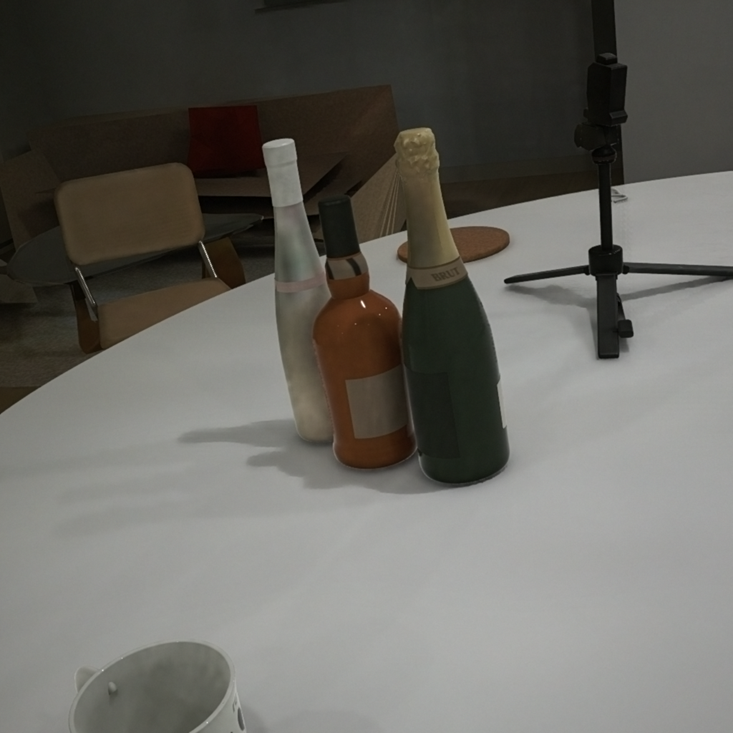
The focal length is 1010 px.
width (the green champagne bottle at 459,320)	0.069 metres
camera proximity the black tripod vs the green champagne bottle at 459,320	The green champagne bottle
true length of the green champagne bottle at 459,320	0.316 metres
